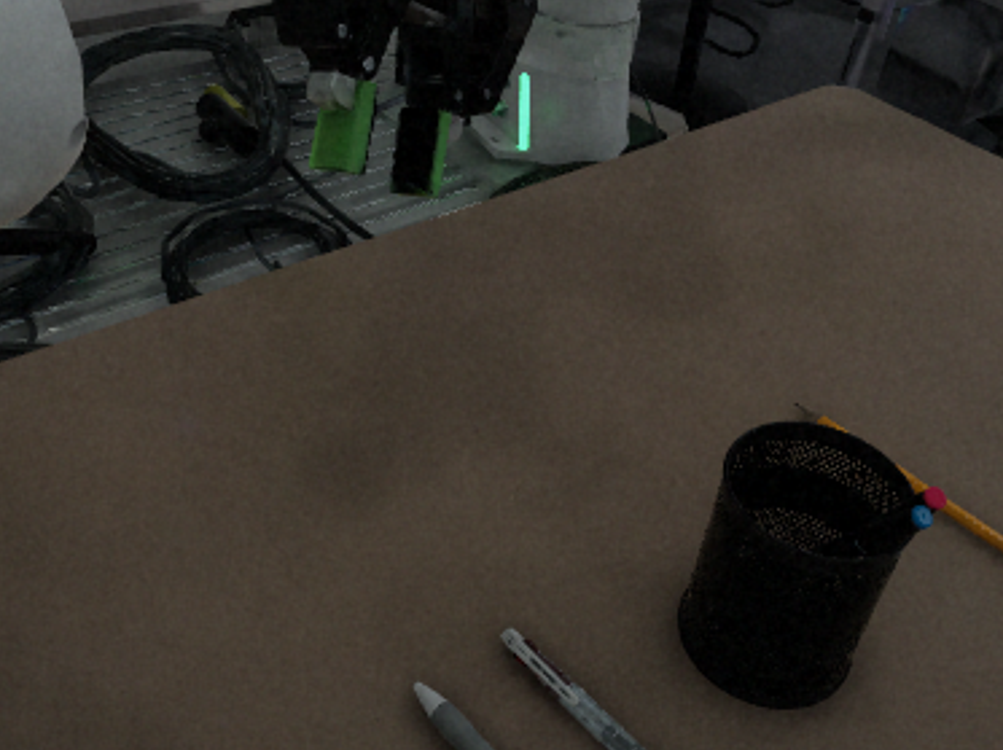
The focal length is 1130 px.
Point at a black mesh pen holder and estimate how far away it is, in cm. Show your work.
Pixel: (810, 625)
Endpoints: (750, 704), (841, 430)
Size in the image = √((841 − 750)² + (704 − 430)²) = 289 px
Real size ≈ 12.7 cm
Distance = focal length × real size ÷ size in the image = 1130 × 12.7 ÷ 289 = 49.7 cm
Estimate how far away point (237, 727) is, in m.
0.46
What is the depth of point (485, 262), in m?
0.74
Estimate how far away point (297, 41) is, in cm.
42.0
